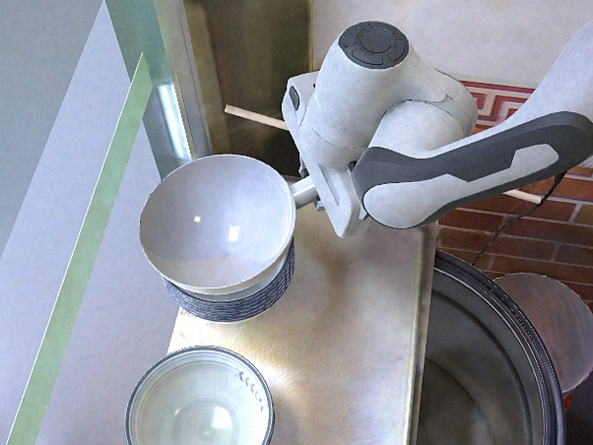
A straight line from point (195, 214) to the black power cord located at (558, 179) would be 55.0 centimeters long.
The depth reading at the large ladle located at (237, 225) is 114.1 centimeters.
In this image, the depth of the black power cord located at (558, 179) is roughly 123.2 centimeters.
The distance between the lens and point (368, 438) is 109.1 centimeters.
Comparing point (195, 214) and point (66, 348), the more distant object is point (195, 214).
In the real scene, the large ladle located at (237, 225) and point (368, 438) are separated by 34.1 centimeters, point to point.
